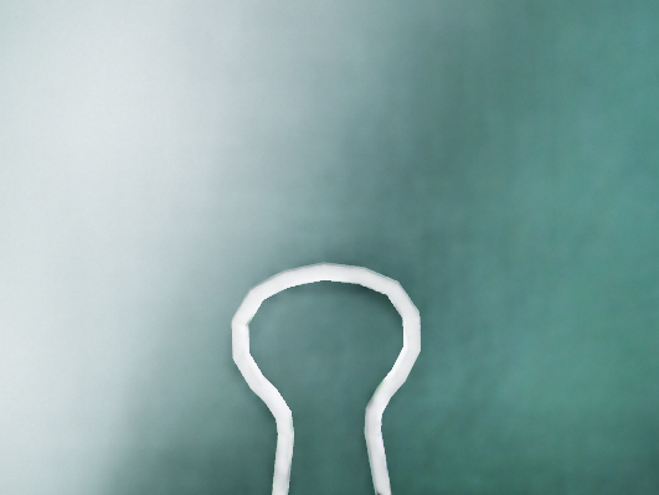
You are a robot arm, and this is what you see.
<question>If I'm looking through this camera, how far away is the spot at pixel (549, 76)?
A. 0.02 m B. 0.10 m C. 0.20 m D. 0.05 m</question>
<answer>B.</answer>
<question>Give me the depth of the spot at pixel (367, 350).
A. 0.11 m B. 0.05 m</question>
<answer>A.</answer>
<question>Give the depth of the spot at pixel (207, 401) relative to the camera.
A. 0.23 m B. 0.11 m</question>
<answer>B.</answer>
